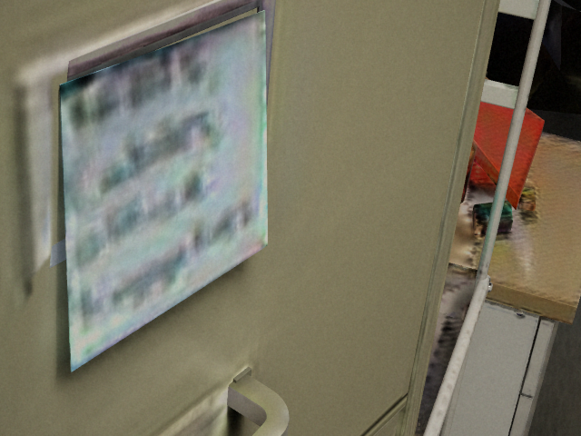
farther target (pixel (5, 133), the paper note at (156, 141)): the paper note at (156, 141)
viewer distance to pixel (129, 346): 12.4 inches
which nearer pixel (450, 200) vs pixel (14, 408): pixel (14, 408)
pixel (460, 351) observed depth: 45.4 inches
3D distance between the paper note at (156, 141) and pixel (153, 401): 3.6 inches
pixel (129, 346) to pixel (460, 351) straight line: 34.2 inches
